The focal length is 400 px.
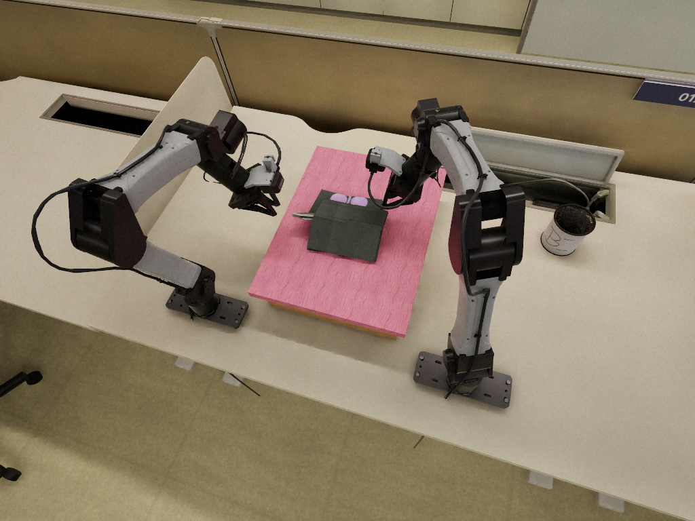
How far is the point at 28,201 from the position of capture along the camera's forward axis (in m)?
1.278

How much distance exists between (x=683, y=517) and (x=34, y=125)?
211.8cm

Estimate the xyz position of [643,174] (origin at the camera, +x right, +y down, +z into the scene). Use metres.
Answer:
(0.852, -0.247, 1.163)

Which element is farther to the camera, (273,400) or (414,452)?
(273,400)

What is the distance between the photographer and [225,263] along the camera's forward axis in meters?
1.071

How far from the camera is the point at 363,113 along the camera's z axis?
128.9cm

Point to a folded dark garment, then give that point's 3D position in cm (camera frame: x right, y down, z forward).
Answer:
(343, 215), at (-1.0, -10.4, 93.5)

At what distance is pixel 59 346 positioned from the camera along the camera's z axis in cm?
179.7

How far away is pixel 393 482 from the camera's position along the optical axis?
144.4 centimetres

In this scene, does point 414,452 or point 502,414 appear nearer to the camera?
point 502,414

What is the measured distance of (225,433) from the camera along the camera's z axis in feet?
5.136

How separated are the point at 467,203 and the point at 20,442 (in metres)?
1.972

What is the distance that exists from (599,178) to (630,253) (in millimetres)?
234

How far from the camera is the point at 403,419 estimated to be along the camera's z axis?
84.7cm

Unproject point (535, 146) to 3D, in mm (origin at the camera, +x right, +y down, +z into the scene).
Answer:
(517, -314, 1107)

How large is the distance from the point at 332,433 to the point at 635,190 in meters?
1.274

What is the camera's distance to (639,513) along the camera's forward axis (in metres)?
1.352

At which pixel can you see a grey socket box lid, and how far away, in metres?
[573,161], 1.104 metres

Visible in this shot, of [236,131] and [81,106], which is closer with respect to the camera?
[236,131]

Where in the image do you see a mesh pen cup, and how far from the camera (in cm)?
[562,232], 95.0 cm
